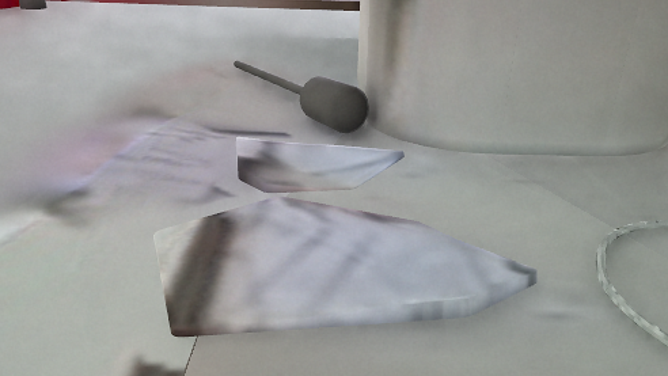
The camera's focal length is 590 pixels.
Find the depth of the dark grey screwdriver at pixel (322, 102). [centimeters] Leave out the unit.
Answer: 17.6
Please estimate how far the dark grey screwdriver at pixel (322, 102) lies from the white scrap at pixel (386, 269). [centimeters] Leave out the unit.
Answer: 8.4
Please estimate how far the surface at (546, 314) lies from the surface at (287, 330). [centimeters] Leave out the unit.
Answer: 4.2
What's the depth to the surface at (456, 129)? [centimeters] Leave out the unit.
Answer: 16.3
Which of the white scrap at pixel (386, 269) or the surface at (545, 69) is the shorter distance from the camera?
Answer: white scrap at pixel (386, 269)
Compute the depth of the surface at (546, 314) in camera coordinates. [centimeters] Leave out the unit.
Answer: 9.4
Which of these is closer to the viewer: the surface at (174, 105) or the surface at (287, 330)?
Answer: surface at (287, 330)
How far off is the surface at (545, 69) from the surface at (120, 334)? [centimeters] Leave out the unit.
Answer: 12.1
